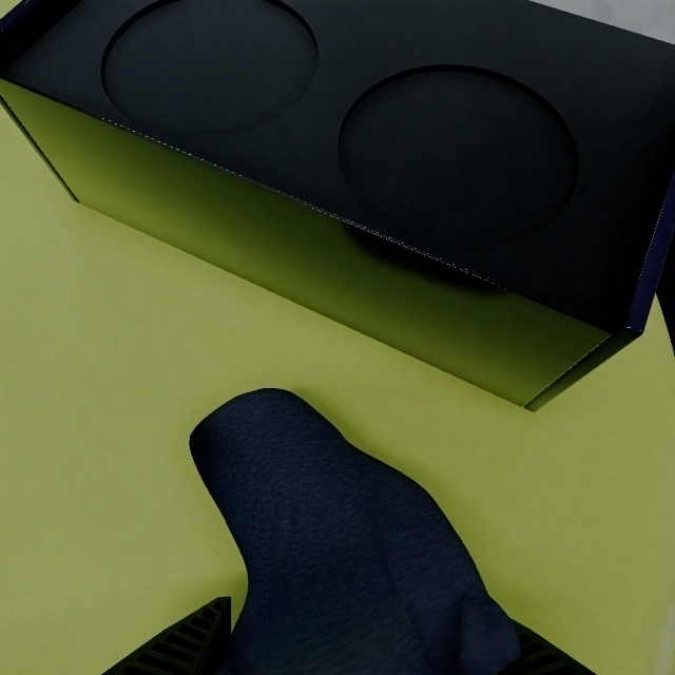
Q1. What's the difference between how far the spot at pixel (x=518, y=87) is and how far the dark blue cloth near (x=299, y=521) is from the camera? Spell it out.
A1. thirty-two millimetres

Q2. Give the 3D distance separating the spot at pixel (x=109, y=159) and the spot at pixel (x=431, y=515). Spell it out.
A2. one hundred eighty millimetres

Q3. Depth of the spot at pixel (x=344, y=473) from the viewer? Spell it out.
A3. one hundred seventy millimetres

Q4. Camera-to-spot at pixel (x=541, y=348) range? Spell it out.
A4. one hundred sixty-five millimetres

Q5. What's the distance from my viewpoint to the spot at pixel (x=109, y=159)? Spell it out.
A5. one hundred ninety-seven millimetres

